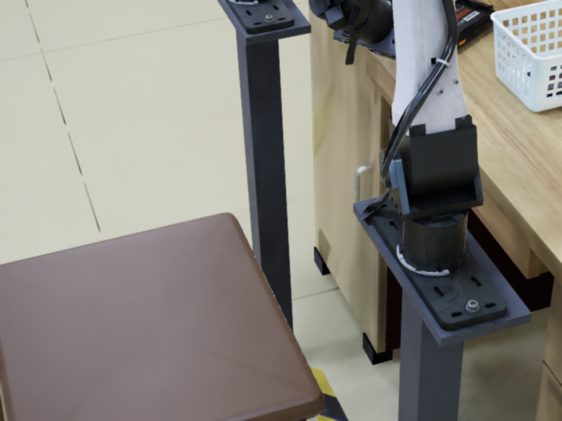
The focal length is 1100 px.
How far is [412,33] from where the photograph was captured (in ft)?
3.220

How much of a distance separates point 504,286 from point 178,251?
0.644 metres

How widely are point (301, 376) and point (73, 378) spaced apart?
0.294 meters

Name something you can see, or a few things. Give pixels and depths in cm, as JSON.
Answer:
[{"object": "white plastic basket", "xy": [532, 95], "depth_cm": 130.2}]

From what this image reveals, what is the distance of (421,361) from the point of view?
45.97 inches

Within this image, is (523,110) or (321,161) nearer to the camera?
(523,110)

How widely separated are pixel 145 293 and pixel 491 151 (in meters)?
0.543

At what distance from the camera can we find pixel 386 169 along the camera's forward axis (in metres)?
1.003

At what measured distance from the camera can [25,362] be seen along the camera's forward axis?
56.54 inches

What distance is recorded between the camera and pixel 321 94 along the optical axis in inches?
77.52

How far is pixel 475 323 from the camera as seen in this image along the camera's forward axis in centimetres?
103.3

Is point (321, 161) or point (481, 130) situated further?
point (321, 161)

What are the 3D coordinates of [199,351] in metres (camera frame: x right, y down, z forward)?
(-0.107, 0.185, 1.439)

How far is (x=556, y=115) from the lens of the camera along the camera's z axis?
131.2cm

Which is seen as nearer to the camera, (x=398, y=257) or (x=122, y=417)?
(x=398, y=257)

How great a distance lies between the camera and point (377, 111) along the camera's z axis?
1.699m

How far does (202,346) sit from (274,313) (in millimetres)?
111

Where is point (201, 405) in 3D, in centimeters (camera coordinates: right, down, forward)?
(-9.9, 24.3, 136.4)
